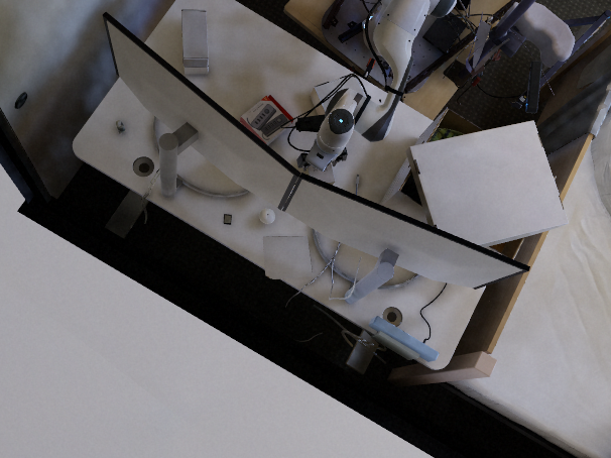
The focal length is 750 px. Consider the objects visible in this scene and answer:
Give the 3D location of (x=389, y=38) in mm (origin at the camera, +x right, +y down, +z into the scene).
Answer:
(227, -511, 2015)

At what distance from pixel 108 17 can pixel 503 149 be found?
1.160m

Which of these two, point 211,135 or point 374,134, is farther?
point 374,134

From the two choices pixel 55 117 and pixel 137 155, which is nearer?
pixel 137 155

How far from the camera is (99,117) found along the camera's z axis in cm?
233.6

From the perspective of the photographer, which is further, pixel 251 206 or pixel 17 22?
pixel 251 206

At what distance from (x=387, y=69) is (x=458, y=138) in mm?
650

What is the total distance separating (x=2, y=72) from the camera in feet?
6.758

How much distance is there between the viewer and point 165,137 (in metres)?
1.904

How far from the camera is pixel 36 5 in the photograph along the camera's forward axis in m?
2.026

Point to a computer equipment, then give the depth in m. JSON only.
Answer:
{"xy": [188, 112], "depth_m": 1.897}

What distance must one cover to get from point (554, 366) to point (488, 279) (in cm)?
83.2

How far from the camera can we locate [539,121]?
10.837ft

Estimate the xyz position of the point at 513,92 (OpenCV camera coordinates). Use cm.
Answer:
(102.0, -66.9, 366.6)

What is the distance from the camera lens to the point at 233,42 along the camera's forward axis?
2.470m

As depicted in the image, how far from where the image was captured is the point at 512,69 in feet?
12.124

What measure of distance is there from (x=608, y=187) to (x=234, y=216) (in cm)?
146.5

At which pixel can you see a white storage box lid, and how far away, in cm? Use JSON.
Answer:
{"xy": [458, 193], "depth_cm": 214.8}

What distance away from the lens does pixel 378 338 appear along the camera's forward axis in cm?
232.3
